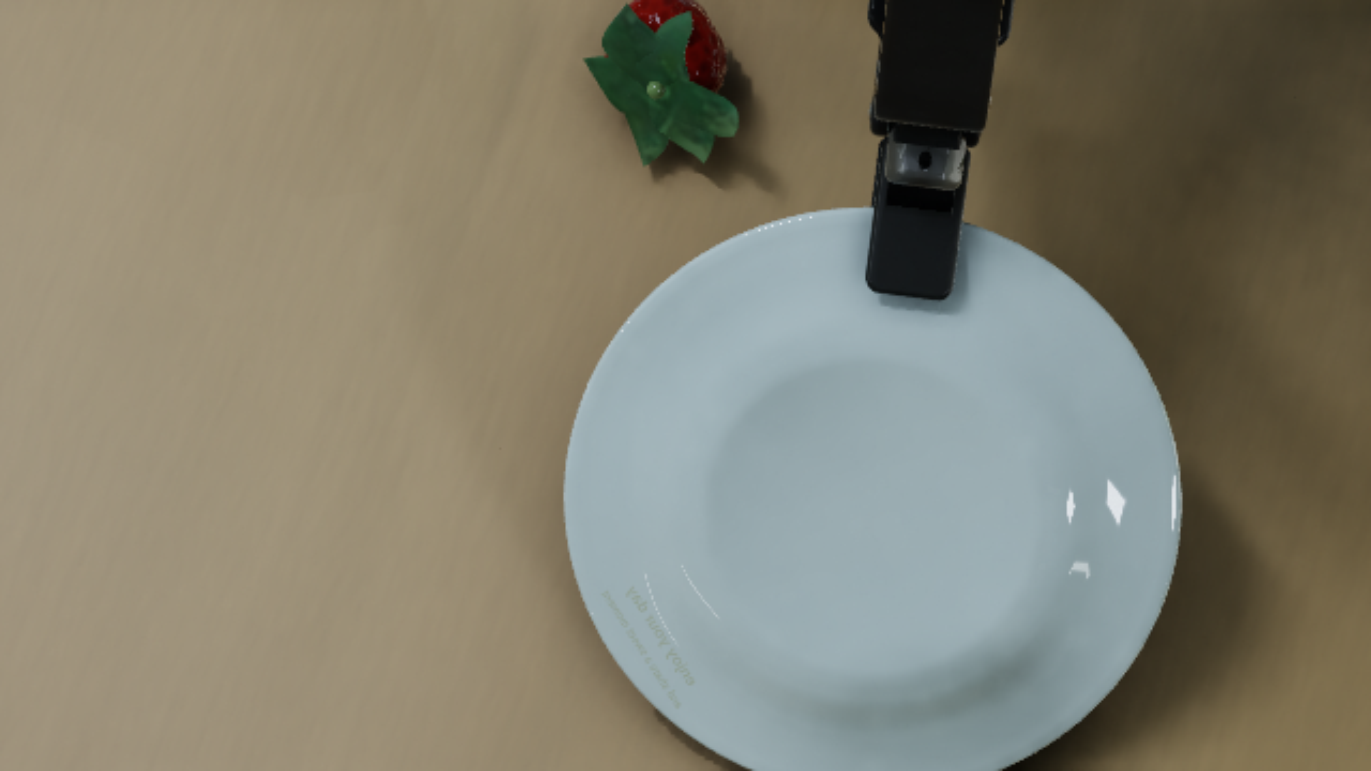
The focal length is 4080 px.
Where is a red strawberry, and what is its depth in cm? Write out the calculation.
Pixel: (641, 80)
Opposite edges: (619, 109), (725, 49)
Apparent size = sqrt((725 - 619)^2 + (109 - 49)^2) = 122 px
Real size ≈ 3.3 cm
Depth = focal length * real size / apparent size = 4080 * 3.3 / 122 = 110.4 cm
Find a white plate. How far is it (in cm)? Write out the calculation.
Pixel: (812, 605)
Opposite edges: (563, 489), (1180, 489)
Apparent size = 1180 - 563 = 617 px
Real size ≈ 15.6 cm
Depth = focal length * real size / apparent size = 4080 * 15.6 / 617 = 103.2 cm
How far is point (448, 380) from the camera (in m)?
1.094
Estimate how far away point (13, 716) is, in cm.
106.6
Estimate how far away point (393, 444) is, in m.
1.088
